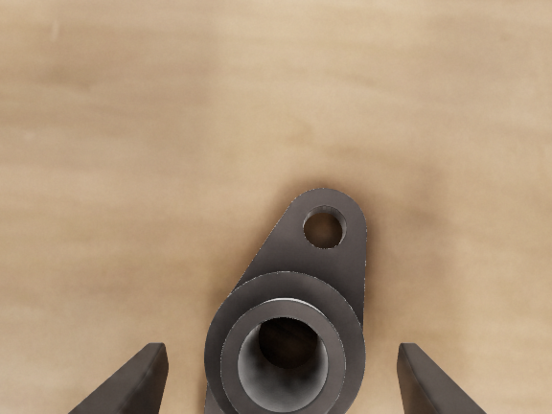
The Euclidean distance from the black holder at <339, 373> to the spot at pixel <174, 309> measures 8 cm.
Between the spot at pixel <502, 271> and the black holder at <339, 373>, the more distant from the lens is the spot at pixel <502, 271>.
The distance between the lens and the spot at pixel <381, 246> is 15 cm.
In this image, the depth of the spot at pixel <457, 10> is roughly 16 cm.
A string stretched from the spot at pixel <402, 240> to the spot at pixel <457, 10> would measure 10 cm.
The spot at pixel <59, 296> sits 15 cm from the camera.
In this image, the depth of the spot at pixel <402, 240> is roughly 15 cm.
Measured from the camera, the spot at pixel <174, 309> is 15 cm away.
